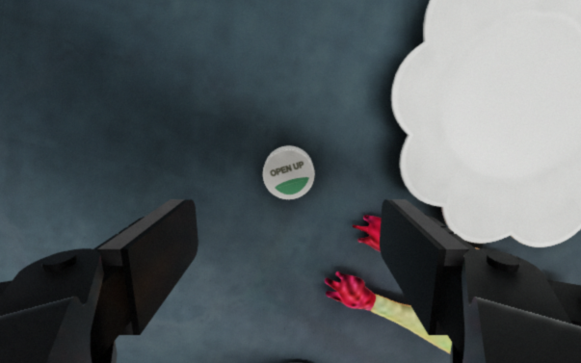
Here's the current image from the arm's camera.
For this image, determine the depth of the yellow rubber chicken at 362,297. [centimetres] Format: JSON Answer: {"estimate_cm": 17.4}
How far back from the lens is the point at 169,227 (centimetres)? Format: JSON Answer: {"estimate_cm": 7.7}
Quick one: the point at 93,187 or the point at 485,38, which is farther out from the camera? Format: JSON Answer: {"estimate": "point at 93,187"}
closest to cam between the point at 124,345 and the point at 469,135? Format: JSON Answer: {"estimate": "point at 469,135"}
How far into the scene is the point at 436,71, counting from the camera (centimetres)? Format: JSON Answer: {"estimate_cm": 14.5}
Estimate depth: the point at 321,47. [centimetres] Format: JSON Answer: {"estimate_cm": 15.0}
